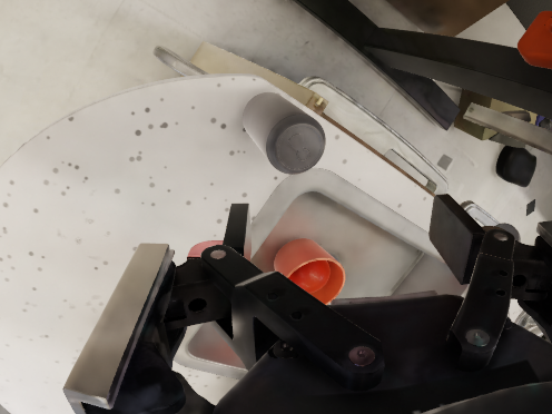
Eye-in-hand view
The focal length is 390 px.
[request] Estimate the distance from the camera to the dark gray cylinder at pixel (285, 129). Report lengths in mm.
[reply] 160 mm
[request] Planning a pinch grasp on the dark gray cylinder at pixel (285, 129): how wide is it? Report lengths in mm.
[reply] 25 mm
